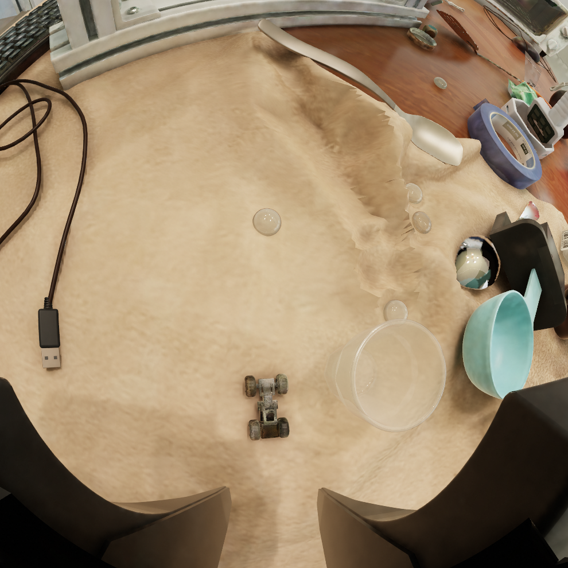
Input: Based on this photo, what's the distance between the silver spoon located at (x=450, y=147) and the spot at pixel (x=121, y=168)?
Output: 268 millimeters.
Input: Figure out whether the silver spoon located at (x=450, y=147) or the usb cable located at (x=47, y=339) is nearer the camera.
Output: The usb cable.
Input: depth of the small toy buggy located at (x=269, y=416)
Output: 158 millimeters.
